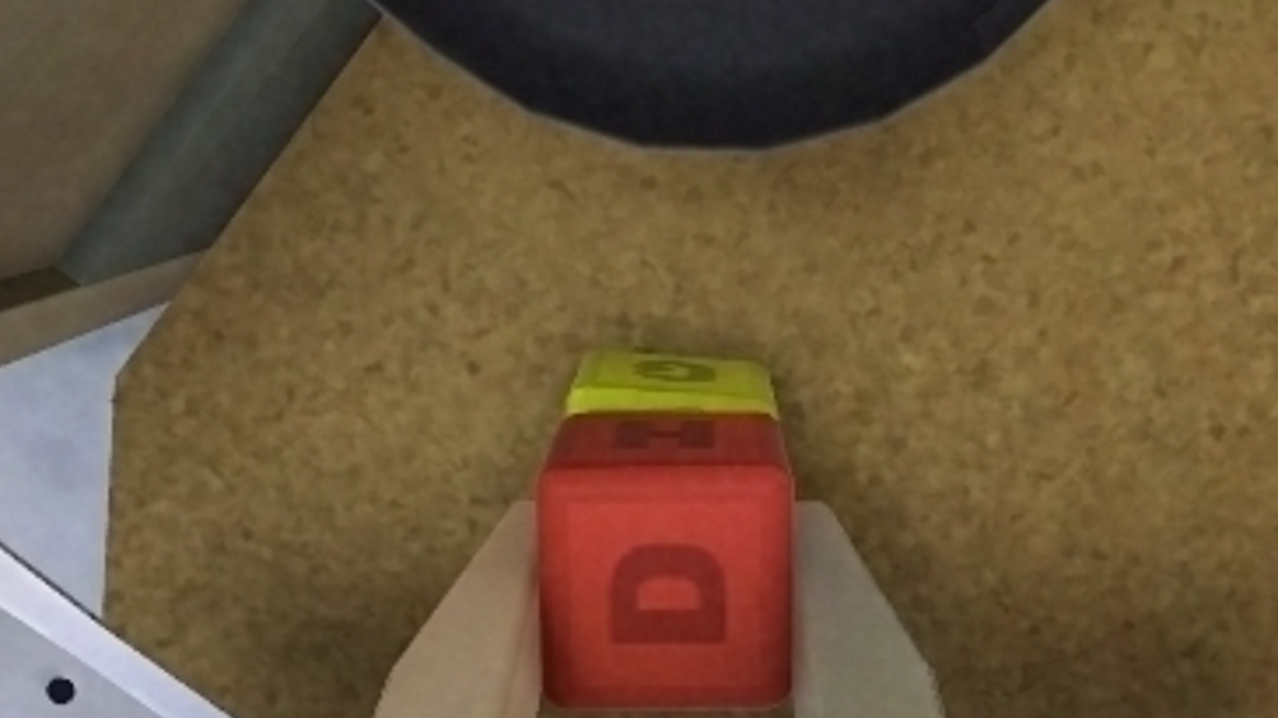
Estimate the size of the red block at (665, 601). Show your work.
Actual size ~ 4.2 cm
Edge pixels: (665, 414), (665, 710)
Apparent size = 710 - 414 = 296 px
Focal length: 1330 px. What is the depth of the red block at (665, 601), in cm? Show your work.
Distance from the camera = focal length * actual size / apparent size = 1330 * 4.2 / 296 = 18.9 cm
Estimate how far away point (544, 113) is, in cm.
8.8
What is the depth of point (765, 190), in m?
0.241
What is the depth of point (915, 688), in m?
0.150
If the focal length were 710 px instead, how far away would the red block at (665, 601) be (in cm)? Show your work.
Distance from the camera = focal length * actual size / apparent size = 710 * 4.2 / 296 = 10.1 cm
